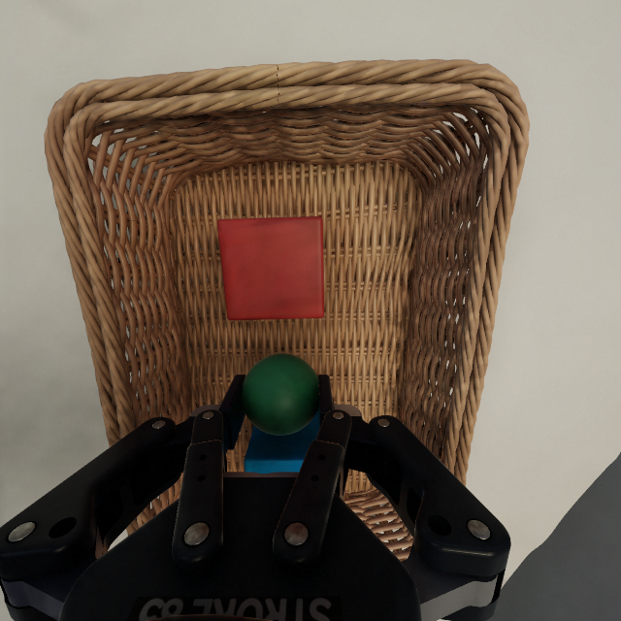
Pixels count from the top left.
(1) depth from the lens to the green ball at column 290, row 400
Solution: 14.8 cm
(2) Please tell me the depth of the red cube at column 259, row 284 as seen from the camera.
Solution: 14.7 cm
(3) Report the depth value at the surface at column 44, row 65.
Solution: 17.2 cm
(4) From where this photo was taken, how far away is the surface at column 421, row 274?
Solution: 18.6 cm
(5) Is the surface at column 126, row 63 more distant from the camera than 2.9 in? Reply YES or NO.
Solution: YES
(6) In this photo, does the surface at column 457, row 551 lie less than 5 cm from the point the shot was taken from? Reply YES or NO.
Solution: NO
